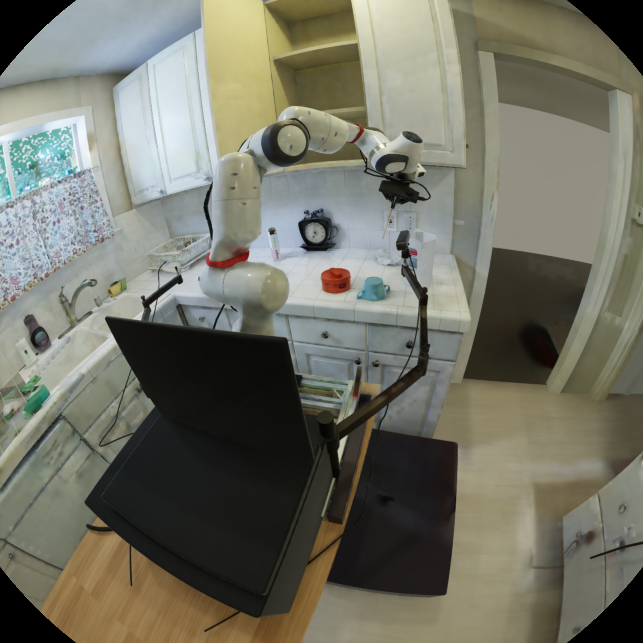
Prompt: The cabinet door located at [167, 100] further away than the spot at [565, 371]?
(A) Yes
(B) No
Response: (B) No

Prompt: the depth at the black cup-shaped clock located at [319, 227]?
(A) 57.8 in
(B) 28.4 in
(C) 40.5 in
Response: (A) 57.8 in

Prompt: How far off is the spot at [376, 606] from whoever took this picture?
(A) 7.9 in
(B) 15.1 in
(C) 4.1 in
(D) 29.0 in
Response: (D) 29.0 in

